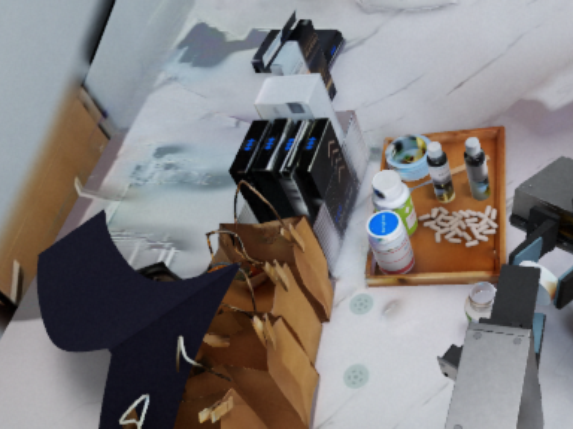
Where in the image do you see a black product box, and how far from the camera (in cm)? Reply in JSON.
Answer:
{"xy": [317, 169], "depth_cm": 95.4}

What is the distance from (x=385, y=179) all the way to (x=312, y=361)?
266 millimetres

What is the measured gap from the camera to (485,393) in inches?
17.43

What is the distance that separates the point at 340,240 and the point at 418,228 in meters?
0.12

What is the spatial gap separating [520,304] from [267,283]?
414 mm

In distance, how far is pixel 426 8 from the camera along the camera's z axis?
4.451ft

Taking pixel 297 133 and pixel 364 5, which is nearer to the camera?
pixel 297 133

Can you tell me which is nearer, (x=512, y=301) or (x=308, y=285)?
(x=512, y=301)

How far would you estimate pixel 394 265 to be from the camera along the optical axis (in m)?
0.95

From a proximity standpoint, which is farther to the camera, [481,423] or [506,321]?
[506,321]

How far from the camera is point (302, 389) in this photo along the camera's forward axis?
0.87 metres

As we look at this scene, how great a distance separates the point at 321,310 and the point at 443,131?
1.209ft

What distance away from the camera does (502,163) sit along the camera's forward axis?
101.5cm

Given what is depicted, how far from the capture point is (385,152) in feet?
3.56

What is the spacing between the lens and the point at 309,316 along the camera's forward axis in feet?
3.01

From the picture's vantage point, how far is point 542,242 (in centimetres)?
59.8

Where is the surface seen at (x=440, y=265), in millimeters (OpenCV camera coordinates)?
(215, 72, 955)

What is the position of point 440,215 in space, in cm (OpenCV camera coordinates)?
(22.6, 0.1, 100.4)
